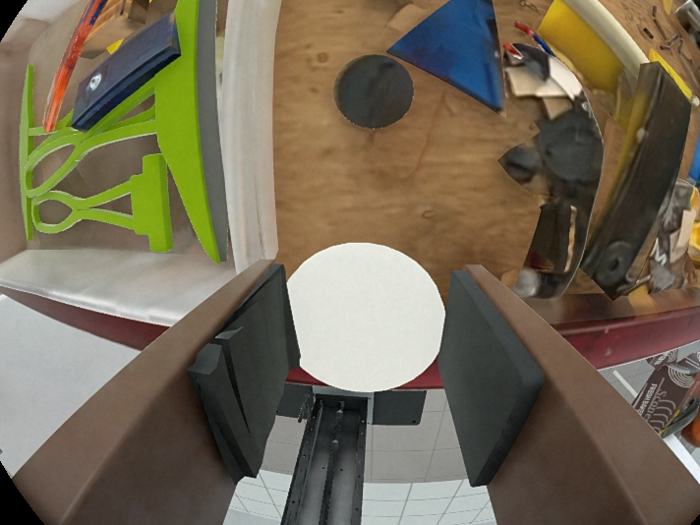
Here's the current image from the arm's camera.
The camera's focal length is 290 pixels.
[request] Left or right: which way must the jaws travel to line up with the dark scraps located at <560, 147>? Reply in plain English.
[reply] Aligning the TCP with the dark scraps located at <560, 147> requires a shift to the right.
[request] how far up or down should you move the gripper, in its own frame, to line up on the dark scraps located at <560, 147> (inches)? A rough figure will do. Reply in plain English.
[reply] The up/down offset of the dark scraps located at <560, 147> from the tool axis, in the tool frame, is 2 inches up.
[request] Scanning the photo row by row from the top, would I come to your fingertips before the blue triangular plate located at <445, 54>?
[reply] No.
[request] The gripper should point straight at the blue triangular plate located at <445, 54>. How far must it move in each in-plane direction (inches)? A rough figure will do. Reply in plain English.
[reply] In its own frame, the gripper should go toward the blue triangular plate located at <445, 54> by 1 inch right and 3 inches up.
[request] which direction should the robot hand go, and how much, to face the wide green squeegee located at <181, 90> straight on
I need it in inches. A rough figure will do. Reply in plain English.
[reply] In the wrist camera view, aligning the jaws with the wide green squeegee located at <181, 90> takes a move of 4 inches left and 3 inches up.
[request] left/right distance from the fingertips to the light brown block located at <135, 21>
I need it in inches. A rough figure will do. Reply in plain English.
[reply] I need to move sideways to line up with the light brown block located at <135, 21>, and the move is 5 inches left.
